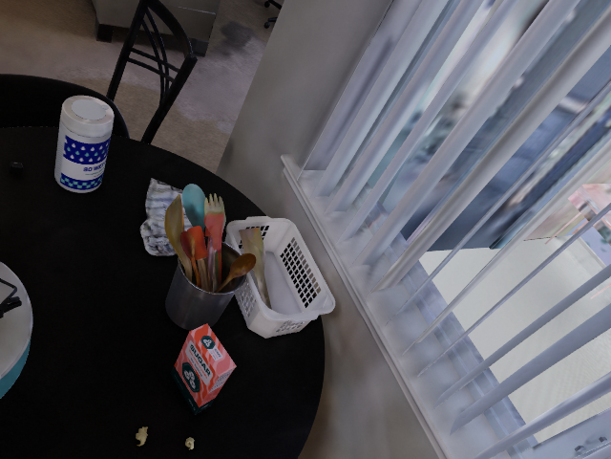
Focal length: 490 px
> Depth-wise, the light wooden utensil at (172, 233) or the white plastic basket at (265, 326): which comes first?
The light wooden utensil
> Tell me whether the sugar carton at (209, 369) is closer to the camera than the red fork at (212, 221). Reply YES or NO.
YES
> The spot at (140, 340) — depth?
Approximately 1003 mm
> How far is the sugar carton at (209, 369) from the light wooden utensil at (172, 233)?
Approximately 263 mm
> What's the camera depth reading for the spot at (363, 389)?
Approximately 1210 mm
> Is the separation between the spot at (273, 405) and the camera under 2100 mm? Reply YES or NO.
YES
